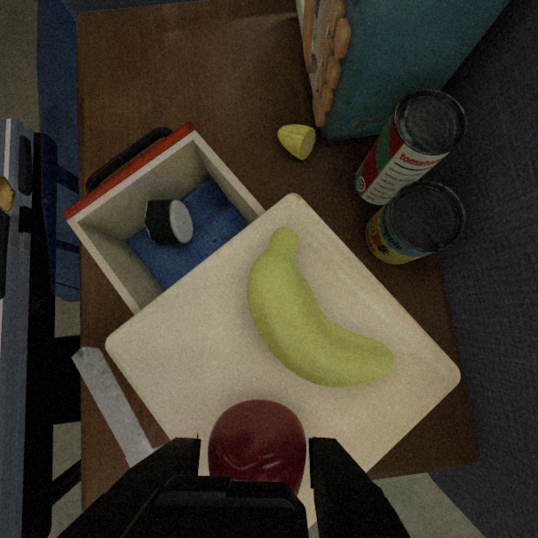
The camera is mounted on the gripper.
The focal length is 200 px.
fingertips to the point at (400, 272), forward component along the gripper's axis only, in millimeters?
Roughly 120 millimeters.

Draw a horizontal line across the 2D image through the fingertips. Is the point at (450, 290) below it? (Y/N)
N.

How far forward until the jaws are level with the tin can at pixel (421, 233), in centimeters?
Around 7.1 centimeters forward.

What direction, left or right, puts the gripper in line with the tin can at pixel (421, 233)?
Right for the tin can at pixel (421, 233).

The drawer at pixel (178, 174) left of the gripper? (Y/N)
Y

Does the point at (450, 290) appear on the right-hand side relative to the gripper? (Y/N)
Y

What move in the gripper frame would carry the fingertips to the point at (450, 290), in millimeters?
You'd move 202 millimeters right, 88 millimeters up and 121 millimeters forward.

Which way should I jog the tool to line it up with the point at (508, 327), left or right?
Should be right.

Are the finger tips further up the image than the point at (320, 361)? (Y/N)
N.

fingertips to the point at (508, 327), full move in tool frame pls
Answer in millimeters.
The TCP reaches the point at (508, 327) after a tool-frame translation of 207 millimeters right, 52 millimeters up and 73 millimeters forward.

